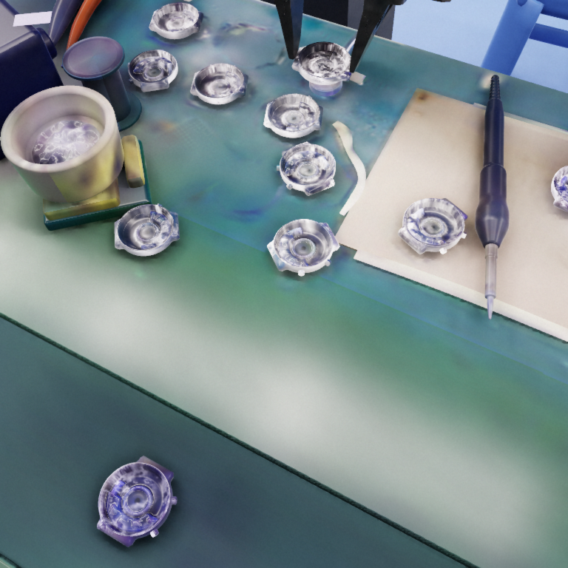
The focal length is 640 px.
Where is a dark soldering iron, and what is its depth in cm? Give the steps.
Location: (491, 185)
Edge pixels: (478, 197), (506, 197)
Span in pixels = 506 - 478 = 28 px
True span ≈ 2.0 cm
Distance = focal length · true span / span in pixels = 640 · 2.0 / 28 = 45.7 cm
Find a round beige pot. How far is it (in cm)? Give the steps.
Location: (75, 126)
Edge pixels: (47, 88), (76, 202)
Span in pixels = √((76 - 47)² + (202 - 88)²) = 118 px
True span ≈ 9.1 cm
Distance = focal length · true span / span in pixels = 640 · 9.1 / 118 = 49.4 cm
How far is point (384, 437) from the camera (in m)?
0.41
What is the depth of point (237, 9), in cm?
63.7
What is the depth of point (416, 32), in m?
1.53
